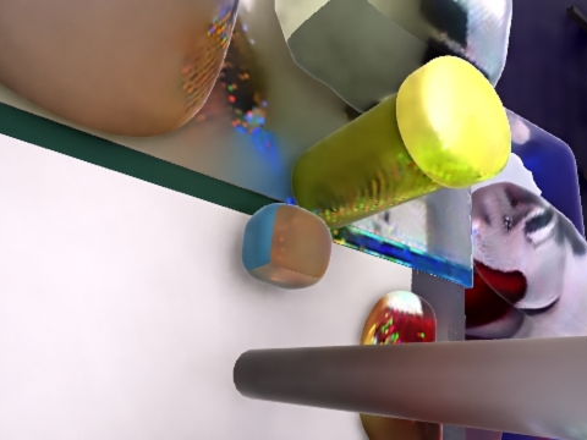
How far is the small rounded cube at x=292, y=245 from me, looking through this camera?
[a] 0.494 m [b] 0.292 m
[b]
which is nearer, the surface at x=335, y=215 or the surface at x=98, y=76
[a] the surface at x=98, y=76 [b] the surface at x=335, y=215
[a]
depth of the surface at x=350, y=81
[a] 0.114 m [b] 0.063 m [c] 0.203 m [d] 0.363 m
[d]
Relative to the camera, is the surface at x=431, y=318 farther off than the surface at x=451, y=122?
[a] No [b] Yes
[b]
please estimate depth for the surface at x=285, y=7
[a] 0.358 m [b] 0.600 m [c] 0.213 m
[a]
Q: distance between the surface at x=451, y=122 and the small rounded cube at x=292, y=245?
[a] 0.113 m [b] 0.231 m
[a]
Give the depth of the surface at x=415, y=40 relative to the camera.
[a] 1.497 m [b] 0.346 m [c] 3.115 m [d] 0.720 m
[b]
